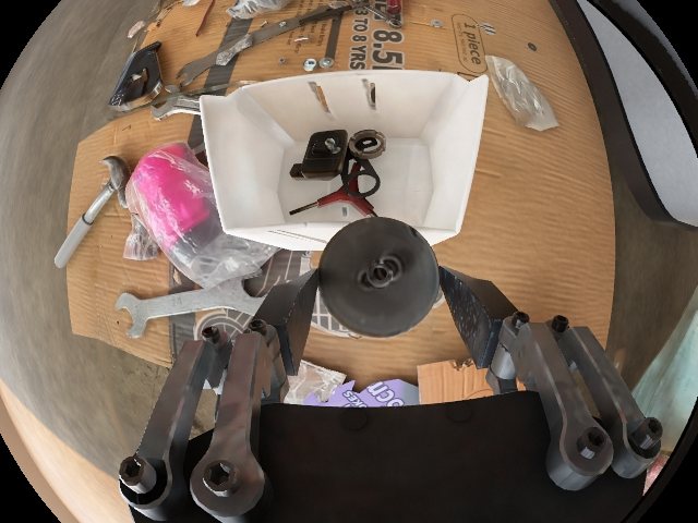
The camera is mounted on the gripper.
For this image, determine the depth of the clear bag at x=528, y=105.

26.7cm

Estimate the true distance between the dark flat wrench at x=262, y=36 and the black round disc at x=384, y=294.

40.3cm

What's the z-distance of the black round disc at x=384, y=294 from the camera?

12.3cm

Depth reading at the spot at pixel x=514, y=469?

2.7cm

